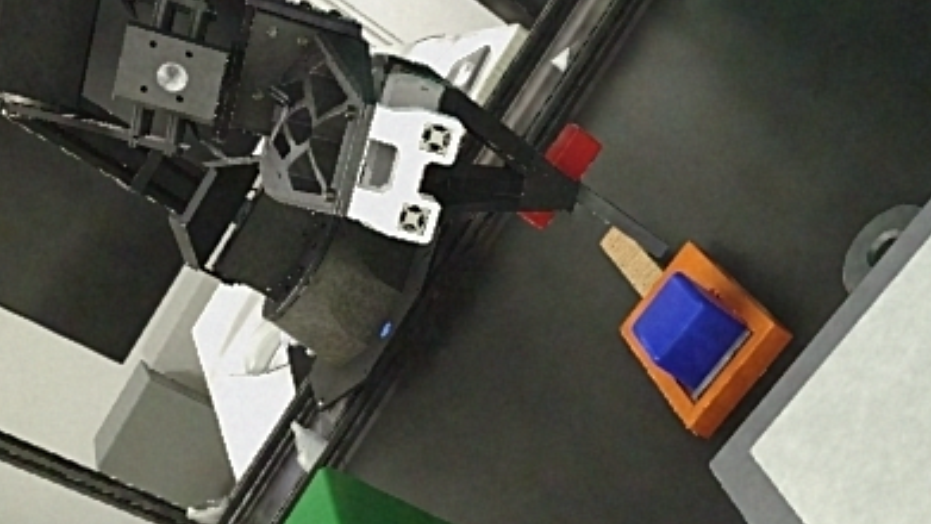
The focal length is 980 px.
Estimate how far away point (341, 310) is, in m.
0.802
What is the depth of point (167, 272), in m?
1.569
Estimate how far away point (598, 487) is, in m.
0.516
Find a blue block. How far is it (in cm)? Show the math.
Position in the image: (686, 337)
Edge pixels: (652, 364), (716, 297)
Size in the image = √((716 − 652)² + (364 − 297)²) = 93 px
Physical size ≈ 4.4 cm
Depth = focal length × physical size ÷ size in the image = 980 × 4.4 ÷ 93 = 46.4 cm
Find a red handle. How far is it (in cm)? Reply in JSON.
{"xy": [570, 151], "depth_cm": 42.4}
